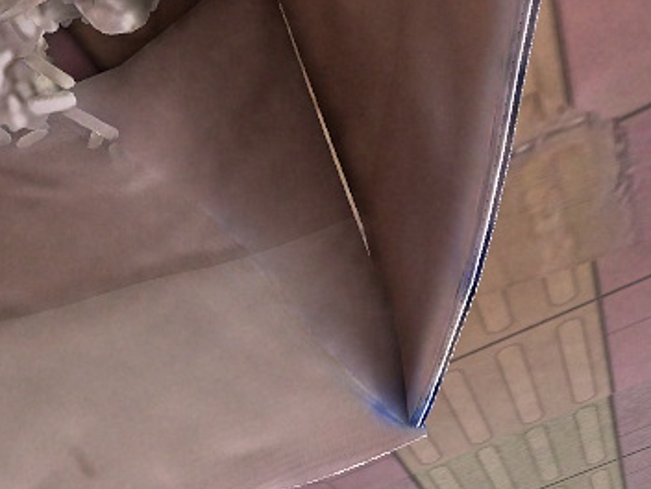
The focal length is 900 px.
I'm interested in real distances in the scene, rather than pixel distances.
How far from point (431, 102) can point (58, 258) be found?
0.233 meters

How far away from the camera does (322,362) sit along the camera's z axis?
0.465 m

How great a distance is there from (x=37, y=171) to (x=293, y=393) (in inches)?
8.94

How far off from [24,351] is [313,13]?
9.58 inches

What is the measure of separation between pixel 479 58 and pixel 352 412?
0.213 metres

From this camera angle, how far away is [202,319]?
468mm

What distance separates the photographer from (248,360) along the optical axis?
463 millimetres

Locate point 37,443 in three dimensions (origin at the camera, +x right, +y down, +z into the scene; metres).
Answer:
(-0.144, 0.100, 0.430)

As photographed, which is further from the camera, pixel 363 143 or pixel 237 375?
pixel 363 143

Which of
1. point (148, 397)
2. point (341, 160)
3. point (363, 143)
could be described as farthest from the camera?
point (341, 160)

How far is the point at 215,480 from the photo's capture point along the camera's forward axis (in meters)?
0.430

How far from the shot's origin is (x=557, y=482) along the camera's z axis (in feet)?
5.294

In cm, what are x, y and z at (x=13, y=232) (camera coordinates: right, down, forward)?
(-18.3, -0.8, 51.0)

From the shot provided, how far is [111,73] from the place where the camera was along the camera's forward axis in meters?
0.610

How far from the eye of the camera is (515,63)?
26.6cm

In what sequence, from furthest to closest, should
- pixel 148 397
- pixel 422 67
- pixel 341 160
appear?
pixel 341 160, pixel 148 397, pixel 422 67

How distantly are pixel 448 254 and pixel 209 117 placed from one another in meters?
0.231

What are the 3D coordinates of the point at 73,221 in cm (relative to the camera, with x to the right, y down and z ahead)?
(-14.7, -1.4, 51.2)

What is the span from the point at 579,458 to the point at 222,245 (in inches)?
47.68

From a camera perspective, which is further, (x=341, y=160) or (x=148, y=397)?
(x=341, y=160)

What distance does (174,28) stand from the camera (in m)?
0.600

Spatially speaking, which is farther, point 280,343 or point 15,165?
point 15,165

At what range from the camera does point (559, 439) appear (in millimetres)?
1453
